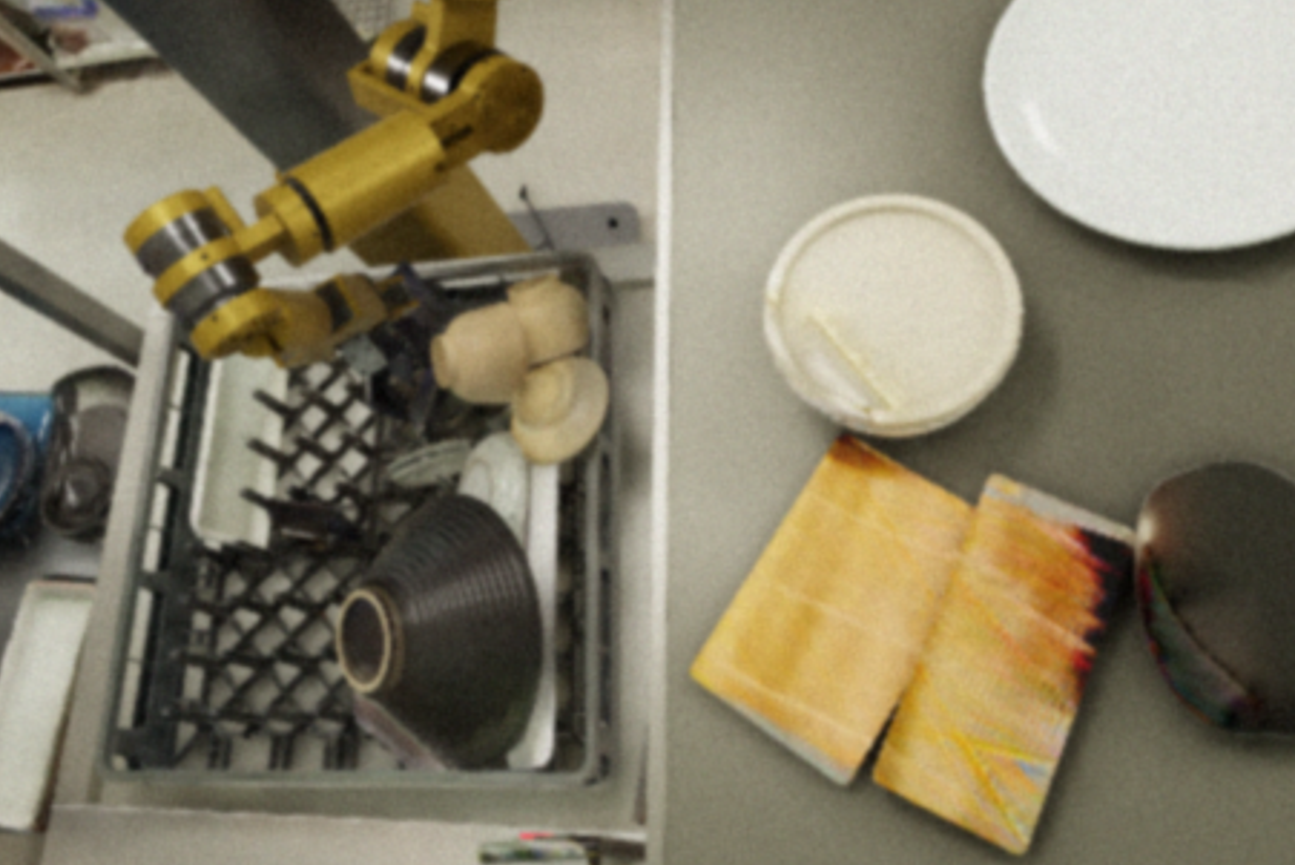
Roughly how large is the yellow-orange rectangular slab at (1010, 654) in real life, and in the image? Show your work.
True span ≈ 15.6 cm
Endpoints: (946, 818), (1070, 502)
Span in pixels = sqrt((1070 - 946)^2 + (818 - 502)^2) = 339 px
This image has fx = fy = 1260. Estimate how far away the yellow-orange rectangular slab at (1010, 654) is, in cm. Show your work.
Depth = focal length * true span / span in pixels = 1260 * 15.6 / 339 = 58.0 cm
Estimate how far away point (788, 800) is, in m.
0.600
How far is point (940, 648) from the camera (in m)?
0.591
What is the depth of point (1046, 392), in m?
0.645
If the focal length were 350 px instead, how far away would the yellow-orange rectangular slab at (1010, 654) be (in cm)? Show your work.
Depth = focal length * true span / span in pixels = 350 * 15.6 / 339 = 16.1 cm
